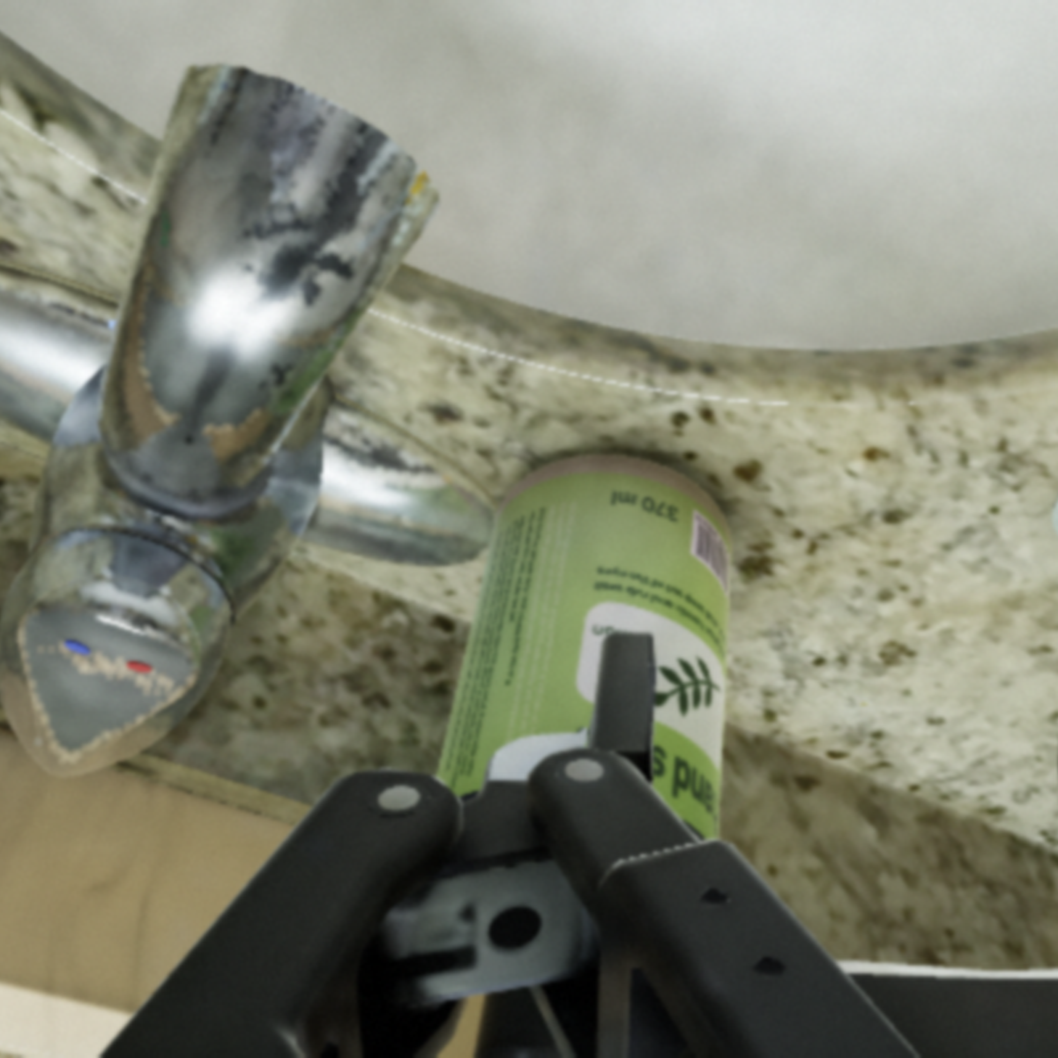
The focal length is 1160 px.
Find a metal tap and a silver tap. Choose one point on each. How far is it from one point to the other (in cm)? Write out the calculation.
Metal tap: at (244, 249), depth ≈ 17.6 cm
Silver tap: at (101, 696), depth ≈ 17.6 cm
Gap in the image plane ≈ 7.1 cm
Depth gap = 17.6 - 17.6 = 0.0 cm
Distance = √(gap in the image plane² + depth gap²) = √(7.1² + 0.0²) = 7.1 cm
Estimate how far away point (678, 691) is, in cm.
26.4
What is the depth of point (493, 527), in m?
0.33
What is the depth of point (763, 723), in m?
0.40
